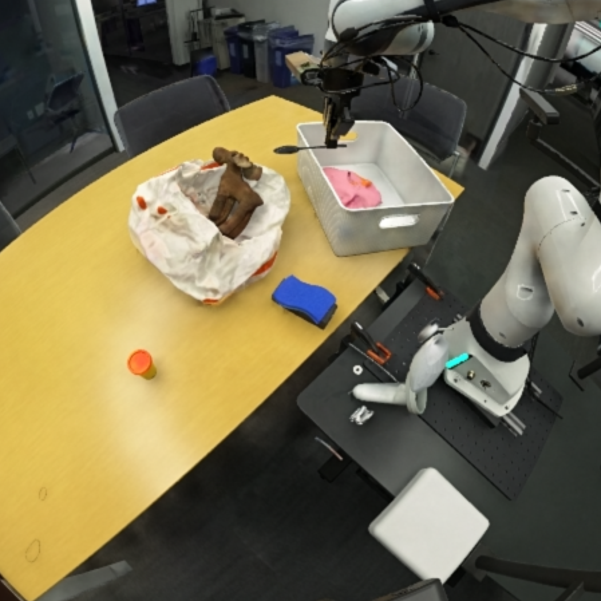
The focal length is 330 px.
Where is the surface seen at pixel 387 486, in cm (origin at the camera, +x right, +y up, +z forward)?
(16.2, -33.8, 51.7)

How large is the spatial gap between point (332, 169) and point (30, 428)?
1007 mm

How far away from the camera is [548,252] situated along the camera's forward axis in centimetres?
33.3

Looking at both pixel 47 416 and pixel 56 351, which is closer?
pixel 47 416

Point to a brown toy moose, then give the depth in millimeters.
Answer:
[234,192], 661 millimeters

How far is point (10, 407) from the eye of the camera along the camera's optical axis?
495 millimetres

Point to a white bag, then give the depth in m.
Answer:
[170, 209], 0.561 m

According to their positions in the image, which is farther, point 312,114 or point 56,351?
point 312,114

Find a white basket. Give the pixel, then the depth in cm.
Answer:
[391,159], 89.3 cm

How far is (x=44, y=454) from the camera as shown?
0.46 metres

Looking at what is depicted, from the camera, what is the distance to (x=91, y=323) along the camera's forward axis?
0.63 m

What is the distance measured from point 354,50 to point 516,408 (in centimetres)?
74.4

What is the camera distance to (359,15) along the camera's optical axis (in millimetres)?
294

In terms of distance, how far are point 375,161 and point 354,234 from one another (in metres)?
0.43

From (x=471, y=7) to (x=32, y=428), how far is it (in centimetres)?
99.7

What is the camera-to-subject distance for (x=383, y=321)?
703 millimetres

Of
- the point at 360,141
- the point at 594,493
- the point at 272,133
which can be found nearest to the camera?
the point at 594,493

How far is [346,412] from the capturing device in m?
0.59

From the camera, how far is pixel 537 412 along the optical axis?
0.59m

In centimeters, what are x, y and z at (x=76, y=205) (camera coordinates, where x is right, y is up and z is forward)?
(-70.2, 30.8, 83.6)
